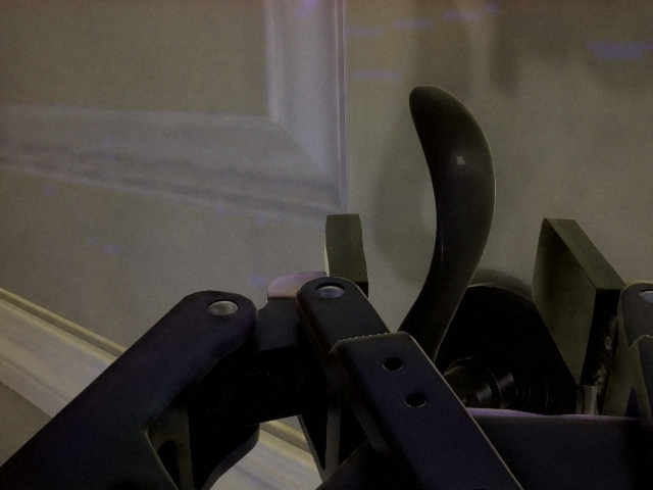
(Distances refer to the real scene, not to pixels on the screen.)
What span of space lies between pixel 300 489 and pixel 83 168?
0.248 metres

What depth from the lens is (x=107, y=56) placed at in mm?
398

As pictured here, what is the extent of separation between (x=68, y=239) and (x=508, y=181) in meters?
0.336

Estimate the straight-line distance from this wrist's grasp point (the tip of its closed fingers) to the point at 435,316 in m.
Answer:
0.035

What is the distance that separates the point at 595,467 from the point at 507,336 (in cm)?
15.5

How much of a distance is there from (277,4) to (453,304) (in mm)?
163

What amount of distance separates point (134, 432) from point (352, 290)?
4.8 cm

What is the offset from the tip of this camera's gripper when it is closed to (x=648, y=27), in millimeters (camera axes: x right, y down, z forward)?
(60, -62, 24)

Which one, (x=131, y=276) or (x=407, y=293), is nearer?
(x=407, y=293)

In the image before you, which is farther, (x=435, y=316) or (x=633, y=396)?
(x=435, y=316)

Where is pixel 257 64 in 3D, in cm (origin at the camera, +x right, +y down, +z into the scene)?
(-3.0, -7.9, 31.2)

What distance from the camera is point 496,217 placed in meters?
0.242

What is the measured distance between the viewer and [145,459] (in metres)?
0.084

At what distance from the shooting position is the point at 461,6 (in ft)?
0.774

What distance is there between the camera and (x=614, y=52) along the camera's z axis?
0.204m

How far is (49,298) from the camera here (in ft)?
1.707

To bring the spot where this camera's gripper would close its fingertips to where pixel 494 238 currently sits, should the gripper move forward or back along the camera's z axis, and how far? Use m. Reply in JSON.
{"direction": "forward", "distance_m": 0.072}

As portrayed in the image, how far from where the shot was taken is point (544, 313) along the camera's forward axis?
0.538ft

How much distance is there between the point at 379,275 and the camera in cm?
28.5

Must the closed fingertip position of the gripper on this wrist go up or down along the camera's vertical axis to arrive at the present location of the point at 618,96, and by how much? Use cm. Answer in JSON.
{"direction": "up", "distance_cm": 4.5}

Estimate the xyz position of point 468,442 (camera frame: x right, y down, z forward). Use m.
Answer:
(0.016, 0.023, 0.082)

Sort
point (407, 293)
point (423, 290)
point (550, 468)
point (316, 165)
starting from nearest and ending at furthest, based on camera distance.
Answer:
point (550, 468), point (423, 290), point (407, 293), point (316, 165)

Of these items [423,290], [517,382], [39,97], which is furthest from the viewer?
[39,97]

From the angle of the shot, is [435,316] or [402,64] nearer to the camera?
[435,316]

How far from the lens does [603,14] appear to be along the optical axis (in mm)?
204

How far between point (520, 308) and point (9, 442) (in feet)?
1.833

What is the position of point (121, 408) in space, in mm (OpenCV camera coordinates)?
(-27, 21, 93)
